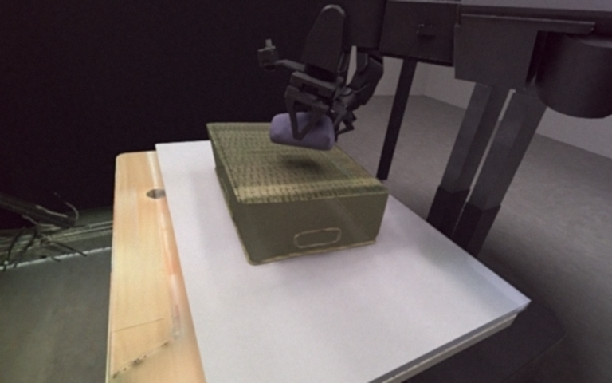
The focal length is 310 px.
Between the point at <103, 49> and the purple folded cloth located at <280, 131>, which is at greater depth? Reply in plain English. The point at <103, 49> is further away.
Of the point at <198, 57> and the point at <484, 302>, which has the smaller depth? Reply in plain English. Should be the point at <484, 302>.
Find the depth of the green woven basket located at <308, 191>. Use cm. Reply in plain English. About 50.9 centimetres.
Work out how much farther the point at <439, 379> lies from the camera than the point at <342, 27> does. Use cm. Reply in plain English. by 33.8 centimetres
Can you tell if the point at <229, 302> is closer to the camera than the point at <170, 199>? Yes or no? Yes
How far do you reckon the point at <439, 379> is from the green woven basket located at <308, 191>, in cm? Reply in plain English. I get 61.4 centimetres.
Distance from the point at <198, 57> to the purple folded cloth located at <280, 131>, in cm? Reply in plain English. I'd say 118.5 centimetres.
